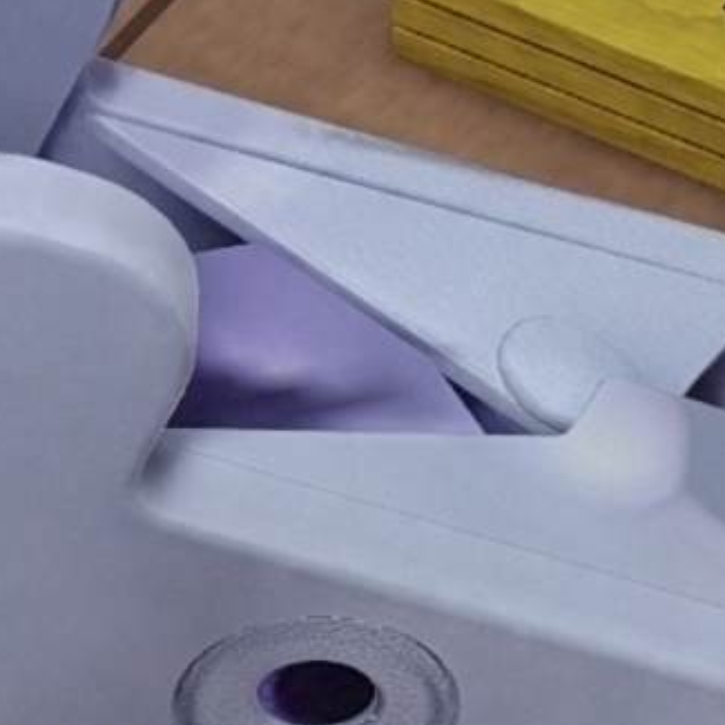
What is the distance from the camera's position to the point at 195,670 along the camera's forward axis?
11.24 inches

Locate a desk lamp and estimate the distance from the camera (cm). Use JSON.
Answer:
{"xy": [496, 511], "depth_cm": 28.8}

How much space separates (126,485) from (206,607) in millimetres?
14

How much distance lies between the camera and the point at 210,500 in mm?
276

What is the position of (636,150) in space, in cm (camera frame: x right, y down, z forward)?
(2.6, -2.0, 38.5)

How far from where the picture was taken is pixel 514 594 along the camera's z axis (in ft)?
0.93

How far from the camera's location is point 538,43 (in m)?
0.38

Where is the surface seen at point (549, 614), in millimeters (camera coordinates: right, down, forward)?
(13, 18, 283)

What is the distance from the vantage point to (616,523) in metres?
0.29

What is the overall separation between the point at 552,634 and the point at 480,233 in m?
0.04

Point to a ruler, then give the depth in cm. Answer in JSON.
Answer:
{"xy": [668, 50], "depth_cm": 37.6}

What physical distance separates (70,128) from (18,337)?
45mm

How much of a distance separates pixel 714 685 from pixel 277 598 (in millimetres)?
33

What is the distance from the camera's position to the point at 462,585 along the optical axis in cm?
28.1

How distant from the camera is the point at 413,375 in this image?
0.30 m

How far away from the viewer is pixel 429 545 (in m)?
0.28
